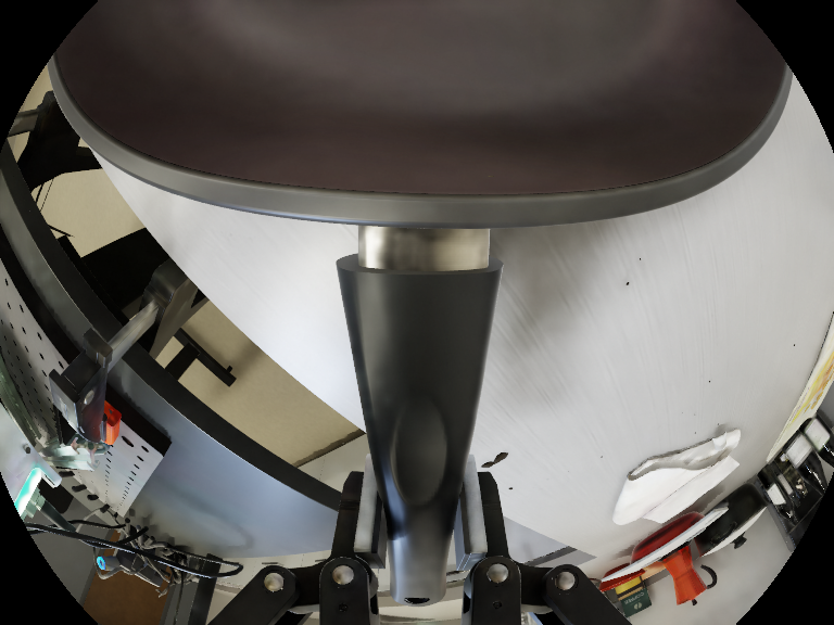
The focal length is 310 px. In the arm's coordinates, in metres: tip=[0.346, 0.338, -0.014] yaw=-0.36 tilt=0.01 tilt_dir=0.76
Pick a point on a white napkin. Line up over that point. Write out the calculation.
White napkin: at (708, 460)
Spot straight below the gripper: (417, 368)
Error right in the image ~ 0.378 m
Error up in the image ~ -0.183 m
Image right, in the arm's axes = (cos(yaw), sin(yaw)) = (cos(-0.36), sin(-0.36)) = (0.936, -0.352)
Image up, in the arm's axes = (-sin(yaw), cos(yaw)) = (0.352, 0.936)
Move = error right * image right + error up * image up = 0.378 * (0.936, -0.352) + (-0.183) * (0.352, 0.936) = (0.289, -0.304) m
New position = tip + move = (0.346, 0.338) + (0.289, -0.304) = (0.635, 0.034) m
Distance to move = sqrt(0.289**2 + (-0.304)**2) = 0.419 m
Already lined up (within 0.02 m)? 0.419 >= 0.02, so no
